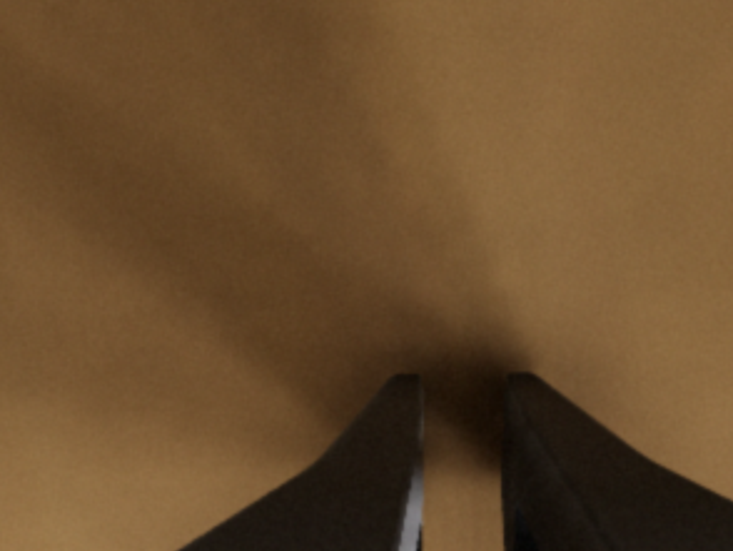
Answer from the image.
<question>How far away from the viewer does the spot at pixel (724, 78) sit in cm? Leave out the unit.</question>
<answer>10.8</answer>
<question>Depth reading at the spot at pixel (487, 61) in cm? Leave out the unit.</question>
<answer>10.8</answer>
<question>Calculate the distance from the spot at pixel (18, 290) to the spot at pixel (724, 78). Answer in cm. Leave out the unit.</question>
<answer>6.9</answer>
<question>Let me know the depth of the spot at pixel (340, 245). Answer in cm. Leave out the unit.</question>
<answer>11.8</answer>
